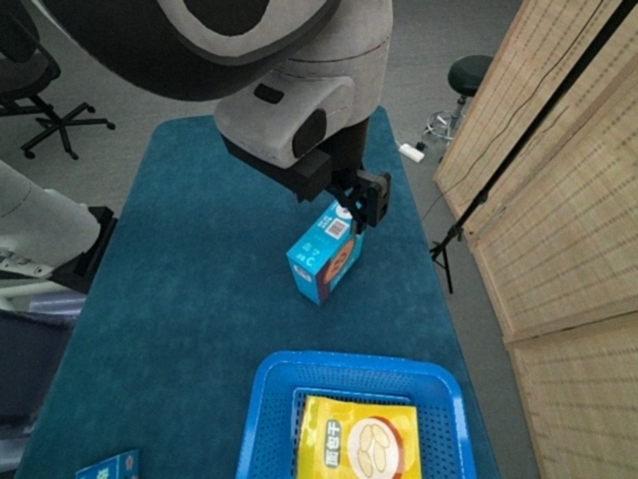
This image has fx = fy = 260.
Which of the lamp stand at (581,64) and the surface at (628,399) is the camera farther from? surface at (628,399)
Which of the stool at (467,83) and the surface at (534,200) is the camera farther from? stool at (467,83)
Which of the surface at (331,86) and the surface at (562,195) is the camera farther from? surface at (562,195)
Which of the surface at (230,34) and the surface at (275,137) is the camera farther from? surface at (275,137)
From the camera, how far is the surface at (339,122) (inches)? 6.9
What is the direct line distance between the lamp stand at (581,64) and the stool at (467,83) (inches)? 38.6
